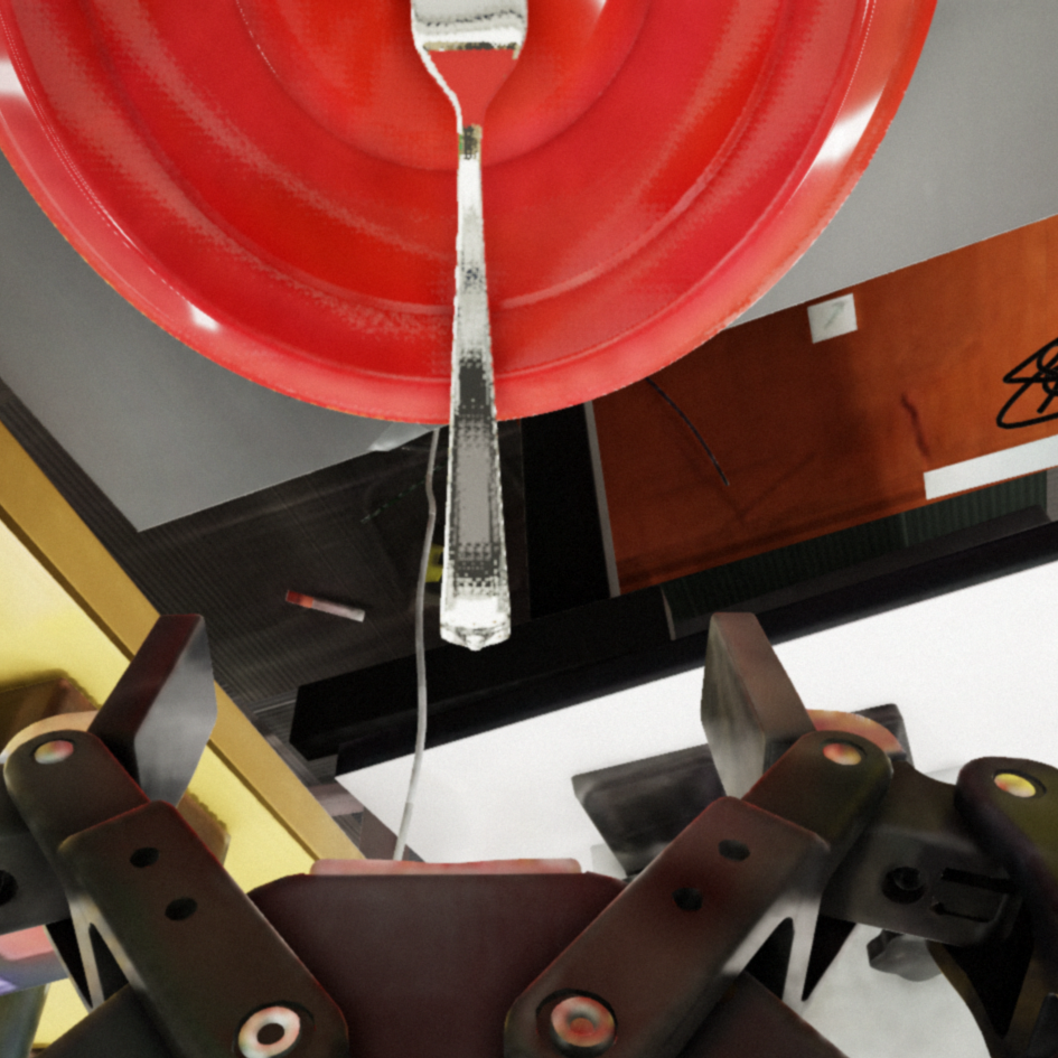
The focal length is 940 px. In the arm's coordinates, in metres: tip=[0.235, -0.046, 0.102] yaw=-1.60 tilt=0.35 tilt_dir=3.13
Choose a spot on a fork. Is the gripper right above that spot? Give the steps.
Fork: at (461, 66)
Where the gripper would land: (464, 451)
Gap right in the picture ≈ 0.000 m
Gap up in the picture ≈ 0.067 m
Picture right, in the arm's axes = (cos(yaw), sin(yaw)) = (cos(-1.60), sin(-1.60)) = (-0.029, -1.000)
Picture up, in the arm's axes = (-sin(yaw), cos(yaw)) = (1.000, -0.029)
Move = gap right × picture right + gap up × picture up = 0.000 × (-0.029, -1.000) + 0.067 × (1.000, -0.029) = (0.067, -0.002) m
New position = tip + move = (0.235, -0.046) + (0.067, -0.002) = (0.302, -0.048) m
Length of the move = √(0.067² + (-0.002)²) = 0.067 m
Lined up (within 0.02 m)? 0.067 ≥ 0.02, so no
